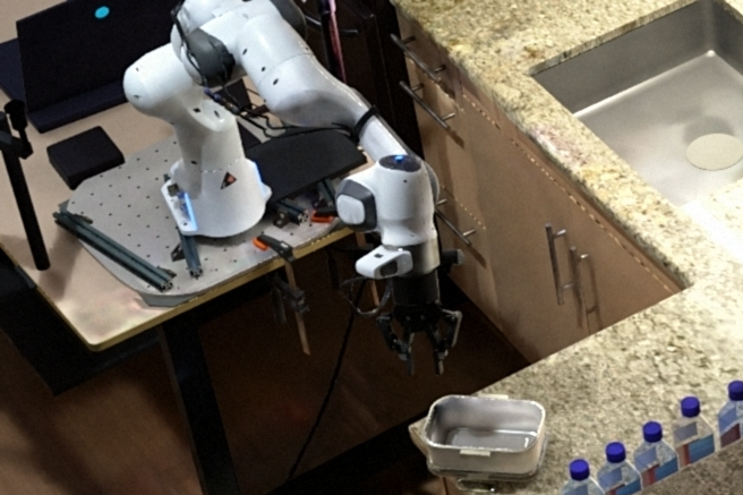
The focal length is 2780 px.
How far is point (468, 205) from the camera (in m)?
5.681
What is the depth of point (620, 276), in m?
5.102
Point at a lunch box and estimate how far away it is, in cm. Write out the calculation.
Location: (489, 440)
Edges: (423, 428), (544, 435)
Span in pixels = sqrt((544 - 423)^2 + (435 - 428)^2) = 121 px
Physical span: about 19.6 cm
Depth = focal length * physical span / span in pixels = 2780 * 19.6 / 121 = 450.3 cm
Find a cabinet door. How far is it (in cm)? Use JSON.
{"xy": [601, 269], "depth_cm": 516.6}
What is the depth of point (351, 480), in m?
5.609
